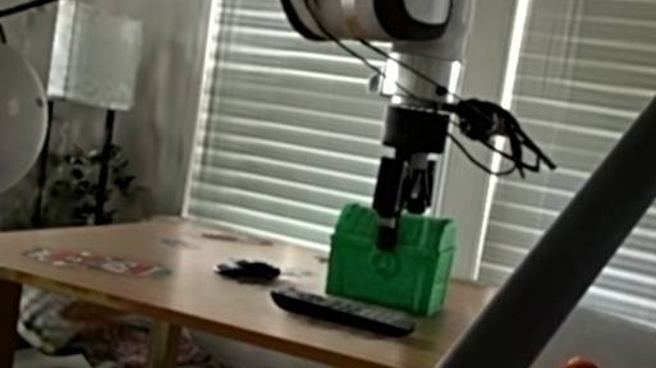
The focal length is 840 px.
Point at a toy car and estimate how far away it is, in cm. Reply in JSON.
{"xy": [229, 270], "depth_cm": 96.9}
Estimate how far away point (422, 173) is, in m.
0.972
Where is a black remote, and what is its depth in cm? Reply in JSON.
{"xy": [388, 323], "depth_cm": 81.0}
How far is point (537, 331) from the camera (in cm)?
33.6
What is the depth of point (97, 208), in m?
2.689
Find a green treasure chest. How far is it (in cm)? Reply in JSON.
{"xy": [422, 291], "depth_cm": 92.8}
